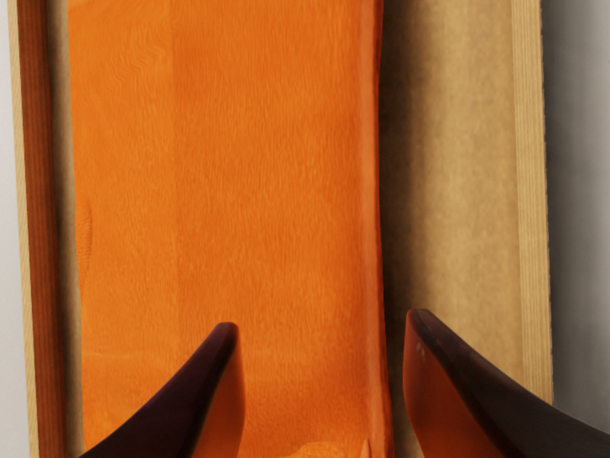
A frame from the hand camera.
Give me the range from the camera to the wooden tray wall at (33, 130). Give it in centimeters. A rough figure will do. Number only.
27
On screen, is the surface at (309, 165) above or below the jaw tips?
above
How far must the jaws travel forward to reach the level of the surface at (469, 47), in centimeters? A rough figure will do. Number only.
8
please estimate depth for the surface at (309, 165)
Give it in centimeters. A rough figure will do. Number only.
18
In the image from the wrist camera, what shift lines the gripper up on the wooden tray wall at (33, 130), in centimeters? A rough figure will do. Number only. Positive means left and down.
+15, -2
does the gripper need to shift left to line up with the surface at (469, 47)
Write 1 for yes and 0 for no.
0
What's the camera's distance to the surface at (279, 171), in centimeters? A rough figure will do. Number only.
18
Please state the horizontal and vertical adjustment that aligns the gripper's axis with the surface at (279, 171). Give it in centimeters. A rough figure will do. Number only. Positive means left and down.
+1, -2
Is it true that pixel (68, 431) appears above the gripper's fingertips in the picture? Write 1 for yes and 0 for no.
0
